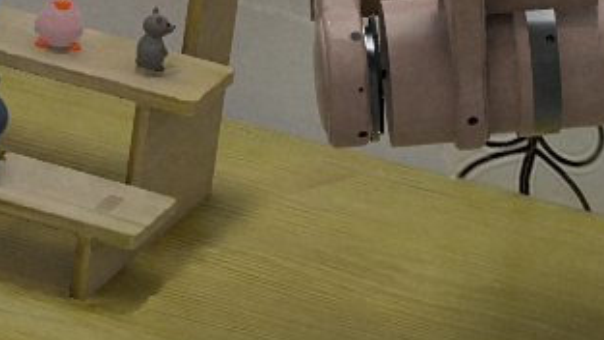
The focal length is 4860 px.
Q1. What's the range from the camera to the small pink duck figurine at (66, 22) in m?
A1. 2.71

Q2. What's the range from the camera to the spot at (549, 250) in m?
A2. 2.81

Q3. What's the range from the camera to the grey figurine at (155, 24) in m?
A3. 2.69

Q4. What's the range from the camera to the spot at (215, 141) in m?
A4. 2.81

